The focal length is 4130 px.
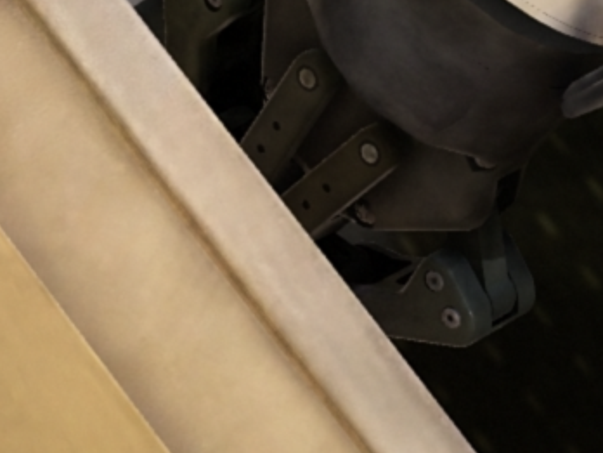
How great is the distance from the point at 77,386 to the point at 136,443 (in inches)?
0.72

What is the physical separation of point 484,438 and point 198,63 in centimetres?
63.1

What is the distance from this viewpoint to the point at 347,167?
101.2 centimetres

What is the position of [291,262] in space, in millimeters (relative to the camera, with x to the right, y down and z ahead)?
(-2, 8, 945)

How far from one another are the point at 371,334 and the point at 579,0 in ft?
0.293

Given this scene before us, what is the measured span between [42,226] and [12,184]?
1.2 centimetres

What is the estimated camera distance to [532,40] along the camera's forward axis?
948mm

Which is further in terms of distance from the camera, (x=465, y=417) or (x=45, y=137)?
(x=465, y=417)

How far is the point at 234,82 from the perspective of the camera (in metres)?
1.063

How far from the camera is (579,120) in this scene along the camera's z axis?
1.684m

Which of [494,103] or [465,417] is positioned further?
[465,417]

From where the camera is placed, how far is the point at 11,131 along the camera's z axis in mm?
956

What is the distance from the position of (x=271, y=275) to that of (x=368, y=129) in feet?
0.239

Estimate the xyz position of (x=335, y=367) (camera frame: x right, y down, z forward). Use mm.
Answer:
(8, 32, 939)

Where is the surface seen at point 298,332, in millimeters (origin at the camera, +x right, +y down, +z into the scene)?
(-1, 24, 941)

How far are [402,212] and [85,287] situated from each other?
0.102 m

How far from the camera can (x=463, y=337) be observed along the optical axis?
3.319ft

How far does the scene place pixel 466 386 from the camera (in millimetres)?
1655

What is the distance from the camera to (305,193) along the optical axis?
1.024 m

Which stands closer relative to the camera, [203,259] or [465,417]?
[203,259]

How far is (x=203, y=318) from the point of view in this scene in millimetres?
945
